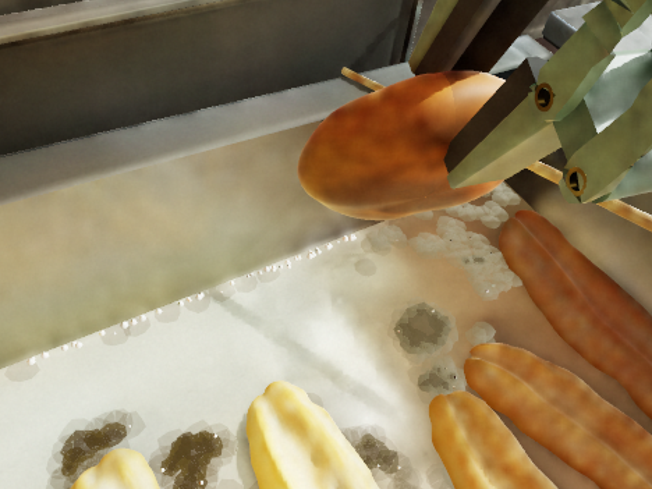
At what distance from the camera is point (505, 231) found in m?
0.52

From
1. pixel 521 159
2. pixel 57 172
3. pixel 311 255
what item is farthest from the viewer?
pixel 311 255

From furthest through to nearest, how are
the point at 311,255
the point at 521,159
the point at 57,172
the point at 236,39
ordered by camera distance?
the point at 311,255 → the point at 236,39 → the point at 57,172 → the point at 521,159

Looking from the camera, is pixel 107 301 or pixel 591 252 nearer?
pixel 107 301

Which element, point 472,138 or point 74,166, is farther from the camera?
point 74,166

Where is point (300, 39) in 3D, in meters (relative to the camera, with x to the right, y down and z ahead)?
(-0.019, -0.156, 0.425)

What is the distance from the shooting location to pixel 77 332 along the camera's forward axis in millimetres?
410

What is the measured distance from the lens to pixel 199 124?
1.195 feet

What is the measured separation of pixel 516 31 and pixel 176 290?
1.121 feet

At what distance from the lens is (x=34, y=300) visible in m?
0.37

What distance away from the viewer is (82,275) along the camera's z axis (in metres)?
0.37

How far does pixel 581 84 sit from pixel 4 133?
13.35 inches

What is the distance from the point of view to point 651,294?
466 mm

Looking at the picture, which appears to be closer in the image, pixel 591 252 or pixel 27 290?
pixel 27 290

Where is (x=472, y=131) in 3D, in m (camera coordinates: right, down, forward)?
(0.041, -0.032, 0.152)

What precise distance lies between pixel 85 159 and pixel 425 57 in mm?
237

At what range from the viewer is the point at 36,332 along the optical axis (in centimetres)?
38.8

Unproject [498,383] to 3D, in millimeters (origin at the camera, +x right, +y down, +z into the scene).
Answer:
(133, 107, 410)

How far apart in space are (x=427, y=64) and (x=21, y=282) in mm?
293

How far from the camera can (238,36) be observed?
1.284 ft

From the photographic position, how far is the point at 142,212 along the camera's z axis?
14.14 inches

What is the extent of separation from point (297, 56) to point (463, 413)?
0.30 metres
